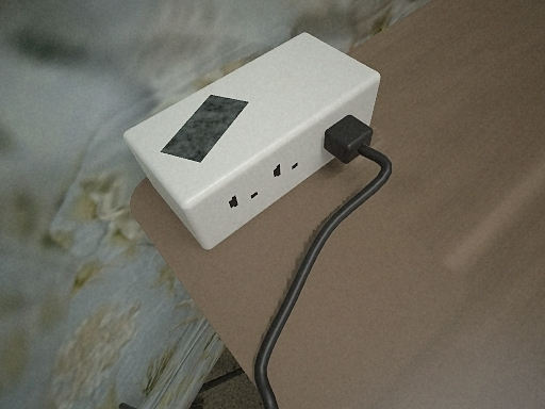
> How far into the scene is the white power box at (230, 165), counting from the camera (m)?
0.161 metres
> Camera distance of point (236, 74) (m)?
0.201 metres
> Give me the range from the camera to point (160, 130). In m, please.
0.178 metres
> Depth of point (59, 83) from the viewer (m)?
0.155 metres
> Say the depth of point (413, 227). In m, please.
0.192 metres
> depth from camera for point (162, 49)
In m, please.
0.183 metres
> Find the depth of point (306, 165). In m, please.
0.201 metres
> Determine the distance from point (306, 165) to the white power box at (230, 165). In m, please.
0.057 metres
